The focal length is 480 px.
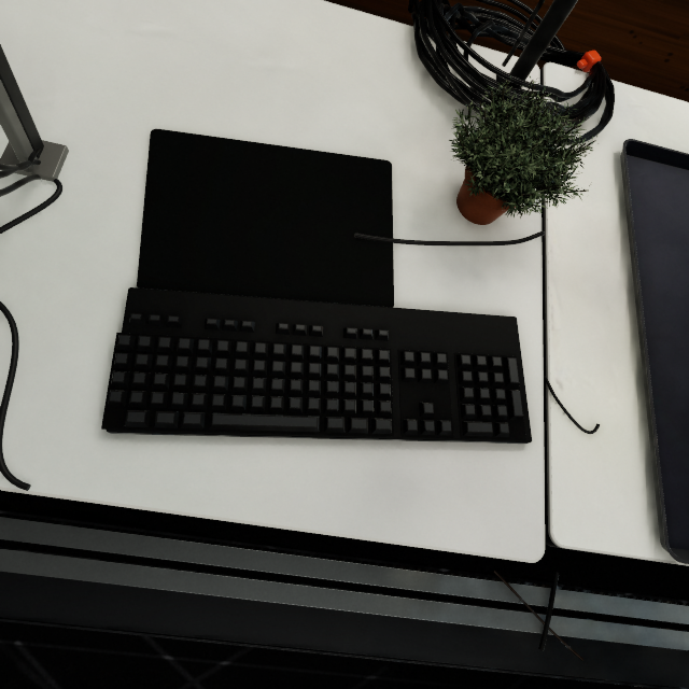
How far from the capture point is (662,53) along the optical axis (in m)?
1.538

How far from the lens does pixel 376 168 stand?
63.7 cm

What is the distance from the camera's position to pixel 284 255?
0.571 m

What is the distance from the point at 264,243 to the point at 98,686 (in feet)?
3.475

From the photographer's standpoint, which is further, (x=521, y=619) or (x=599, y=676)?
(x=599, y=676)

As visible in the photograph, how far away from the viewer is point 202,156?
592 millimetres

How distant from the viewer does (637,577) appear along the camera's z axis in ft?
2.464

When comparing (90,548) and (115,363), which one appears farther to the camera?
(90,548)

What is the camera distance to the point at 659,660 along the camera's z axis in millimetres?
758

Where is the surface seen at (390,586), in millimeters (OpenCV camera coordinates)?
(62, 325, 644)

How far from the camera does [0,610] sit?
2.030ft

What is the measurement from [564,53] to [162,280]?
767 mm

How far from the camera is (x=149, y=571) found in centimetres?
59.6

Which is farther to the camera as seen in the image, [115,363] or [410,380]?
[410,380]

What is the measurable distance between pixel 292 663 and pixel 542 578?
687 millimetres

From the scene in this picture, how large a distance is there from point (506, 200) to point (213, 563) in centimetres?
58.1

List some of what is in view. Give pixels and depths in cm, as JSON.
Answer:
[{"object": "potted plant", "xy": [502, 178], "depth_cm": 53.0}, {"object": "black keyboard", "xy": [184, 338], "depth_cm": 49.9}]

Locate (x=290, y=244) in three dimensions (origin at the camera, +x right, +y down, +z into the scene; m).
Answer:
(-0.066, -0.120, 0.577)
